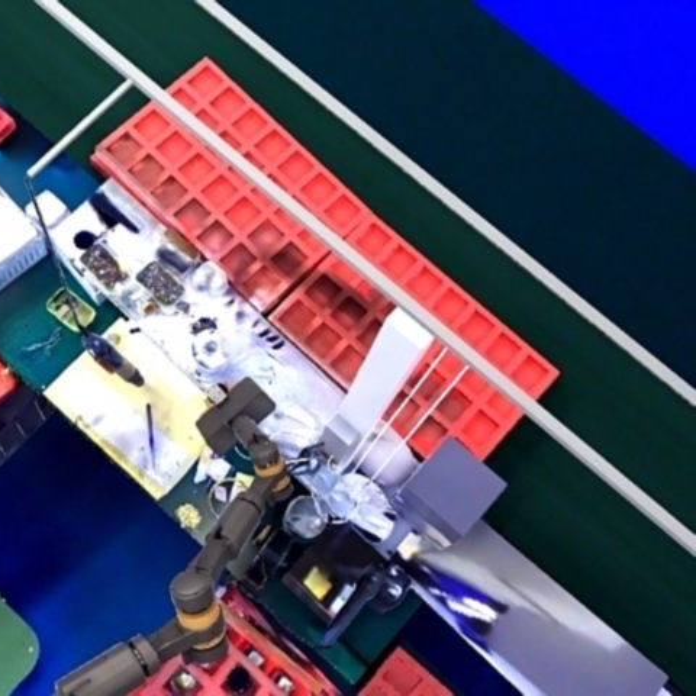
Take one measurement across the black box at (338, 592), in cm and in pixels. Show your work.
Real span ≈ 17.5 cm
Edges: (318, 616), (376, 549)
Apparent span = √((376 − 318)² + (616 − 549)²) = 89 px
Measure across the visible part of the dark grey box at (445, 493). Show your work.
Real span ≈ 13.7 cm
Edges: (416, 468), (476, 520)
Apparent span = √((476 − 416)² + (520 − 468)²) = 79 px
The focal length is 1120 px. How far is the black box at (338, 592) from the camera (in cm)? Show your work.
Depth = focal length × real span ÷ apparent span = 1120 × 17.5 ÷ 89 = 220.2 cm
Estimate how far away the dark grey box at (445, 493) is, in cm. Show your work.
Depth = focal length × real span ÷ apparent span = 1120 × 13.7 ÷ 79 = 194.2 cm
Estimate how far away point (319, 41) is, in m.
2.562
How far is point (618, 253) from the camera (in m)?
2.431
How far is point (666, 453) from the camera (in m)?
2.301
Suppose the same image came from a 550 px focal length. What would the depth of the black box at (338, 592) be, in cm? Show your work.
Depth = focal length × real span ÷ apparent span = 550 × 17.5 ÷ 89 = 108.1 cm
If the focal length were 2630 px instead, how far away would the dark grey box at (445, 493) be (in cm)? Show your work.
Depth = focal length × real span ÷ apparent span = 2630 × 13.7 ÷ 79 = 456.1 cm
